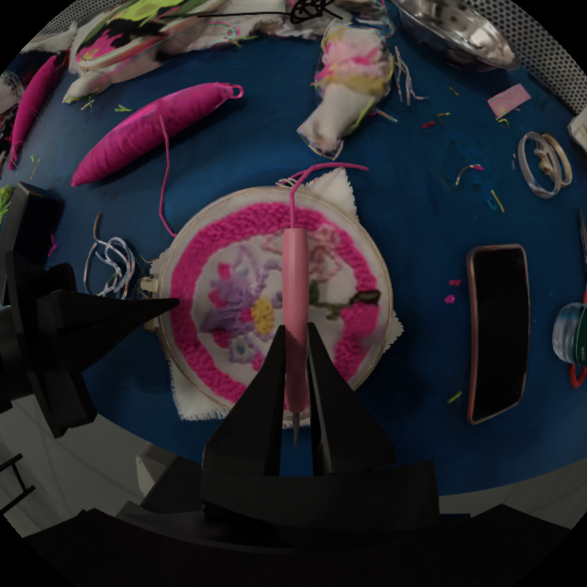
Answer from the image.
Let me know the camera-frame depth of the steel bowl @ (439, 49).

14.0 cm.

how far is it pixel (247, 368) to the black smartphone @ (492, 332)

20.4 cm.

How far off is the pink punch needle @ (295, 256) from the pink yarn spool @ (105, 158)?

18.8 cm.

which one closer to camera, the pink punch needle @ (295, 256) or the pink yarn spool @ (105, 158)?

The pink punch needle.

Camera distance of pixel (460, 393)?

17.4 cm.

